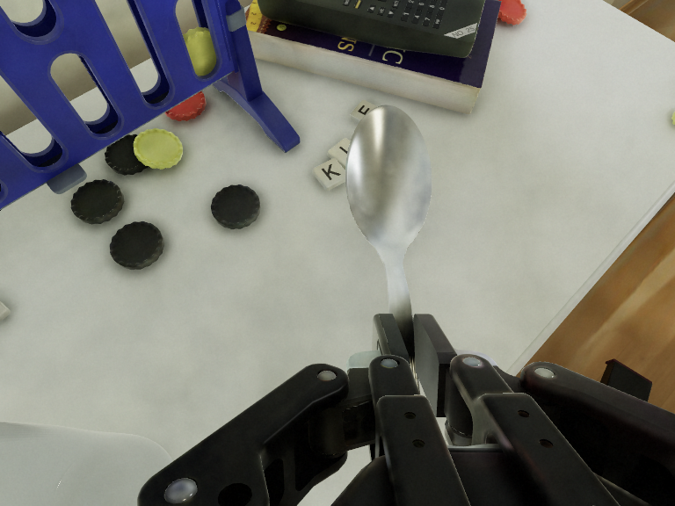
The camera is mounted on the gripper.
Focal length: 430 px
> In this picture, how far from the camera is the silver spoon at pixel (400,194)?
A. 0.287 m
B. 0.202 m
B. 0.202 m
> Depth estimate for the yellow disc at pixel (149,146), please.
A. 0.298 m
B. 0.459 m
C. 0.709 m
A. 0.298 m
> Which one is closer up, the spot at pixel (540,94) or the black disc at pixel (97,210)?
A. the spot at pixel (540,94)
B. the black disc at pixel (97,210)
B. the black disc at pixel (97,210)
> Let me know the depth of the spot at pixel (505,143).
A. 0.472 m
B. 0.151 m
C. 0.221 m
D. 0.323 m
D. 0.323 m
